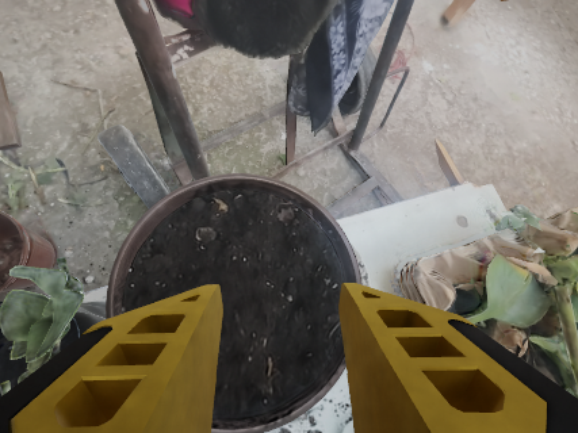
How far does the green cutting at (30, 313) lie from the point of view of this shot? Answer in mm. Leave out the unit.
137
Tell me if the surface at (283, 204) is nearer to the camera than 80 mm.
No.
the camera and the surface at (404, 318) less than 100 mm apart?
Yes.
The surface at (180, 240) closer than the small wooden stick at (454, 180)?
Yes.
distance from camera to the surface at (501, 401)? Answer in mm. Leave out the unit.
44
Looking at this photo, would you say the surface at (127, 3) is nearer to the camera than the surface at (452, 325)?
No.
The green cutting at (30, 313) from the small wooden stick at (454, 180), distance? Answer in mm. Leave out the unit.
426
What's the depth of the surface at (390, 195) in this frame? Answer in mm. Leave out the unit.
737
